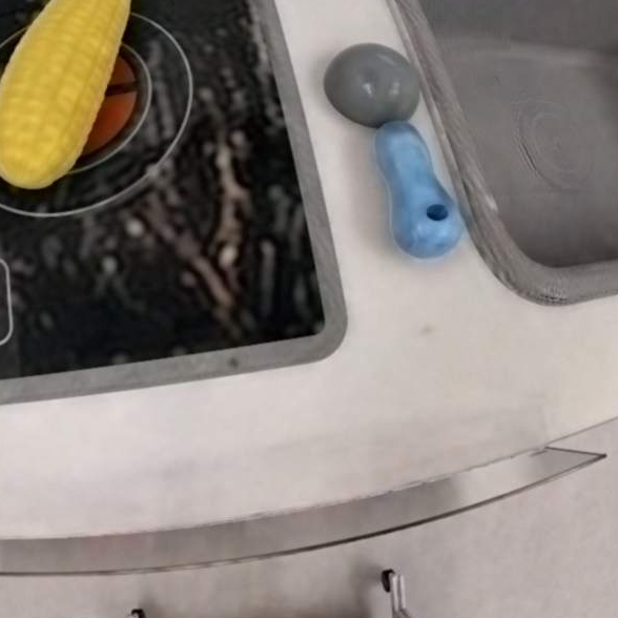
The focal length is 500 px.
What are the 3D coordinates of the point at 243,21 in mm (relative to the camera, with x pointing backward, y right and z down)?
(-162, -21, -107)

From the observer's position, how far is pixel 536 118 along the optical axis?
258 mm

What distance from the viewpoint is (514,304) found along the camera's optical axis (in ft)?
0.54

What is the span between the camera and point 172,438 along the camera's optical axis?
139 millimetres

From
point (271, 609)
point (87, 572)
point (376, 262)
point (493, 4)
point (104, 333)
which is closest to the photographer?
point (87, 572)

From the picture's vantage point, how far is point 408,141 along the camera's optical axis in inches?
5.94

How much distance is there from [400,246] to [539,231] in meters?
0.14

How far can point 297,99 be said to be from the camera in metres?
0.16

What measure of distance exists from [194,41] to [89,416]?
13.4 centimetres

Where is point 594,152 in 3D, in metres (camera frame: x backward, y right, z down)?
(-0.263, 0.180, -0.093)

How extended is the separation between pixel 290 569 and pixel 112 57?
83.1 centimetres

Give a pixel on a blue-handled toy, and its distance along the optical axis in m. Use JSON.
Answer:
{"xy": [424, 230], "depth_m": 0.143}

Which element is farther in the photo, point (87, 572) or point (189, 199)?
point (189, 199)

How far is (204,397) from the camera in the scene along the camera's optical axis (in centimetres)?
14.3

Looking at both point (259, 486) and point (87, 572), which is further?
point (259, 486)

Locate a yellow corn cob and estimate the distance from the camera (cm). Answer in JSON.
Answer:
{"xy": [58, 104], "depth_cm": 11.3}

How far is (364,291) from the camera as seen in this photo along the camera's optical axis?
0.16 meters

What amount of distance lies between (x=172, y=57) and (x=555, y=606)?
1.16 meters

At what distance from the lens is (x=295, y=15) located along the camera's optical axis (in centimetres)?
17.1
